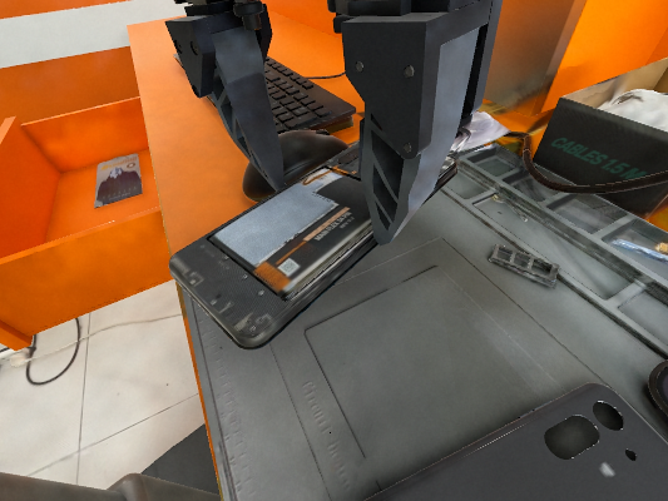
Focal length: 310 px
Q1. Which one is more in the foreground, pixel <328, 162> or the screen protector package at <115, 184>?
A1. Closer: pixel <328, 162>

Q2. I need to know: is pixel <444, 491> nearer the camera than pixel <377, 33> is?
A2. No.

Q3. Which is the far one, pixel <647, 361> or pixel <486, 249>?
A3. pixel <486, 249>

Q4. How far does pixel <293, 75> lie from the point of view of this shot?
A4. About 41.9 cm.

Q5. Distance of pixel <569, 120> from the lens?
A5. 23.1 cm, roughly.

